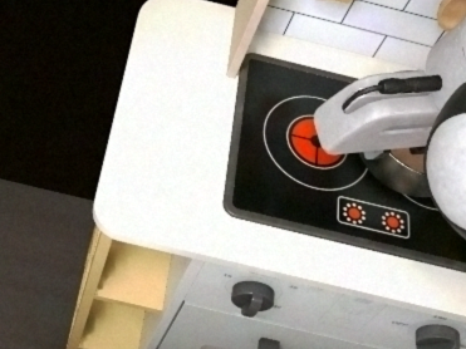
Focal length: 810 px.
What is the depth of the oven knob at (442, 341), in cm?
71.6
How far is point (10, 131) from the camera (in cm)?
136.7
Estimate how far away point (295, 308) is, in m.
0.766
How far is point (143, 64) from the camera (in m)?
0.792
